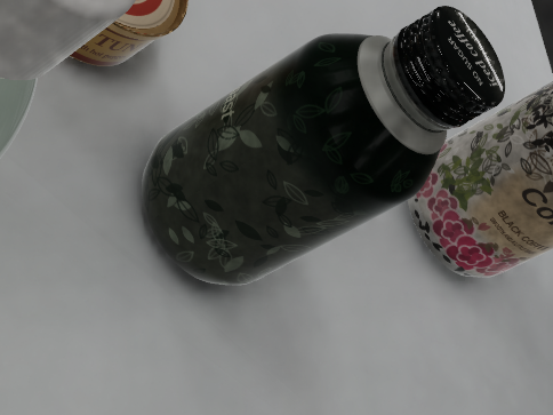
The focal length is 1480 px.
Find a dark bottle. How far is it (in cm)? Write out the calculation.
Position in the image: (317, 129)
Edges: (244, 83), (335, 237)
Size in the image = sqrt((335 - 244)**2 + (237 - 83)**2) = 179 px
True size ~ 6.3 cm
Distance = focal length * true size / size in the image = 1480 * 6.3 / 179 = 52.1 cm
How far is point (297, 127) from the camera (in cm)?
50.2
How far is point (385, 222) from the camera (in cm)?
66.6
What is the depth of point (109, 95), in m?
0.574
